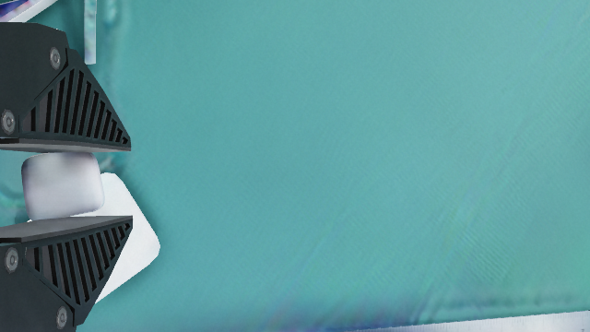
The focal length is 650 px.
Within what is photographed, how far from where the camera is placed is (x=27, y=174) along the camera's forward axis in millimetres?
201

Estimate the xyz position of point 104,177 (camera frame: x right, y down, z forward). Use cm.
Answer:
(-7.2, 0.4, 24.7)

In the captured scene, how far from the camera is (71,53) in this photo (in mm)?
170

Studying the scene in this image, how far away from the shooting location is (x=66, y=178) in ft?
0.671

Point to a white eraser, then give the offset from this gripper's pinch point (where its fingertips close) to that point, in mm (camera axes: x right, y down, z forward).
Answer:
(49, 189), offset (-11, 1, -7)

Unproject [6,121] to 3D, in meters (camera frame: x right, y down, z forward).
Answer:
(-0.062, -0.010, 0.140)

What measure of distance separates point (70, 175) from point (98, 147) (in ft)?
0.087

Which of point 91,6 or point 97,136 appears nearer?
point 97,136

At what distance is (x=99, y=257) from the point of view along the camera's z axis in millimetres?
183

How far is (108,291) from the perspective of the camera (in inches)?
9.73

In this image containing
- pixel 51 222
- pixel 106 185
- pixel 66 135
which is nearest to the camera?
pixel 66 135

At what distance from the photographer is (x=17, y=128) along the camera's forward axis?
14.5 centimetres

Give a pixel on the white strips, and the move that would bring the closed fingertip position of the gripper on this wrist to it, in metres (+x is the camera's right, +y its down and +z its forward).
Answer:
(91, 5), offset (-0.012, -0.067, 0.040)

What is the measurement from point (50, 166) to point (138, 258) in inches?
2.43

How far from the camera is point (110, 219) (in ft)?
0.633

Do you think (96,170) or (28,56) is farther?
(96,170)

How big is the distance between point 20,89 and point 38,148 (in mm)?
35

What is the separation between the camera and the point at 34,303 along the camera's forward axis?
0.490 ft

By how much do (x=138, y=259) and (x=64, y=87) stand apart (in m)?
0.101
